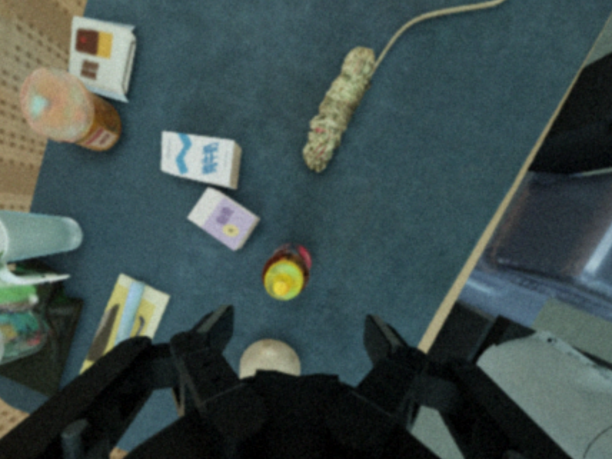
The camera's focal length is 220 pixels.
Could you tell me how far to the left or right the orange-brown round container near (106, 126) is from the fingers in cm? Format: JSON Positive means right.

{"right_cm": -29.7}

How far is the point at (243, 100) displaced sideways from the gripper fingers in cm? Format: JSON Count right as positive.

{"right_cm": -9.3}

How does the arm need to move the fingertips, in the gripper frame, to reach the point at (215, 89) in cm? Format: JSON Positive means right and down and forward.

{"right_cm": -13.8, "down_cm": -27.2, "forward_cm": 23.9}

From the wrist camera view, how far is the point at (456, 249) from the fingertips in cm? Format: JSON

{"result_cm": 35.3}

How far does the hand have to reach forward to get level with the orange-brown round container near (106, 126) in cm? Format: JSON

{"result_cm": 21.1}

